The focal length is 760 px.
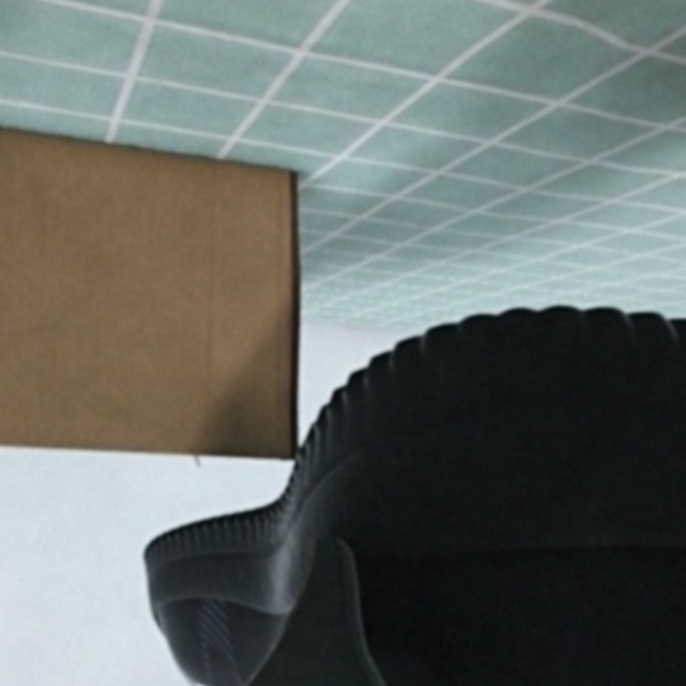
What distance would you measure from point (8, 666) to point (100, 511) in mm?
165

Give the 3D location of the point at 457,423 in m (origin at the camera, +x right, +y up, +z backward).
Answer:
(0.016, -0.012, -0.113)

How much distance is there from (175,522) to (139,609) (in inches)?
3.63

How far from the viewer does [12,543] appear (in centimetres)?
67.3

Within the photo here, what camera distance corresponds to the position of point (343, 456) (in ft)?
0.436

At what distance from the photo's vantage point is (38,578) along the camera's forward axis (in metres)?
0.681

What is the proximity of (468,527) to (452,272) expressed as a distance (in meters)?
0.466

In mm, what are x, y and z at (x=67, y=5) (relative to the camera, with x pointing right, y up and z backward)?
(-79, 96, -215)

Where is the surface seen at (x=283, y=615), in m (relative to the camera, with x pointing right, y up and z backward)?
(-0.015, -0.066, -0.179)

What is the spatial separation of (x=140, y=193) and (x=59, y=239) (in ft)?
0.130

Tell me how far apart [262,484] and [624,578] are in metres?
0.711

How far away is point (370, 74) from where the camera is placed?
0.258 metres

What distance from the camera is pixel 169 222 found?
321 mm

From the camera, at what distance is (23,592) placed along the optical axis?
0.673 m

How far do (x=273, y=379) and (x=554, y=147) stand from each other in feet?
0.485

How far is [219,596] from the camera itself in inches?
8.50

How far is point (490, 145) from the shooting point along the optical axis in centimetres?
32.0

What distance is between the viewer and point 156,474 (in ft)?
2.435
